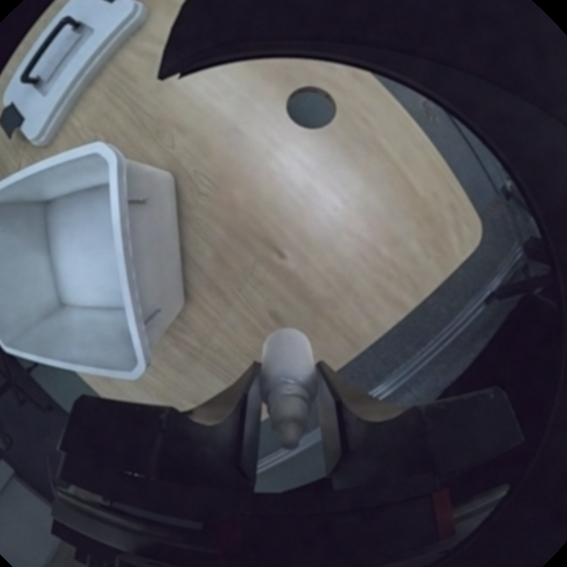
> In terms of distance from the camera, does the white bottle seen at x=287, y=350 exceed the white box lid seen at x=53, y=91? Write 1 for yes and 0 for no.
0
> In terms of distance from the camera, does the surface at x=274, y=363 exceed the surface at x=262, y=138? Write 1 for yes and 0 for no.
0
> In terms of distance from the camera, does the surface at x=417, y=255 exceed the surface at x=539, y=261? Write 1 for yes and 0 for no.
0
> In terms of distance from the camera, does the white plastic box seen at x=74, y=264 exceed the surface at x=85, y=425? Write 1 for yes and 0 for no.
1
